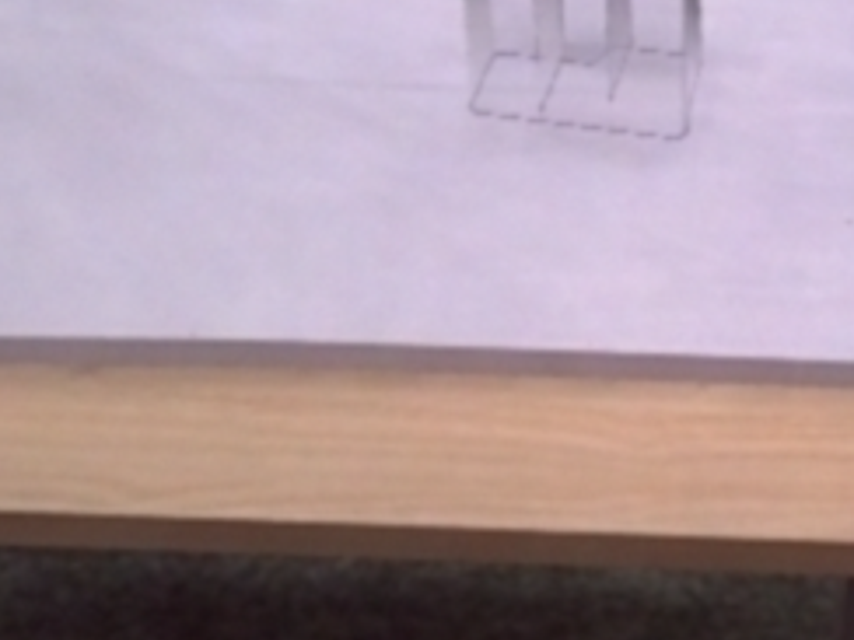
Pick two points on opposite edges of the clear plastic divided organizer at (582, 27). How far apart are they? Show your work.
True span ≈ 13.6 cm
Edges: (462, 14), (702, 41)
Span in the image = √((702 - 462)² + (41 - 14)²) = 242 px
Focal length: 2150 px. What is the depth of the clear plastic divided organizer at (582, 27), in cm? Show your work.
Depth = focal length · true span / span in the image = 2150 · 13.6 / 242 = 120.8 cm
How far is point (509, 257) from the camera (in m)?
1.143
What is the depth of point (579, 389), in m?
1.092
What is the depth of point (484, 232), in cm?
115.8
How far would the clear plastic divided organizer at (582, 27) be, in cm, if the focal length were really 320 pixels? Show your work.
Depth = focal length · true span / span in the image = 320 · 13.6 / 242 = 18.0 cm
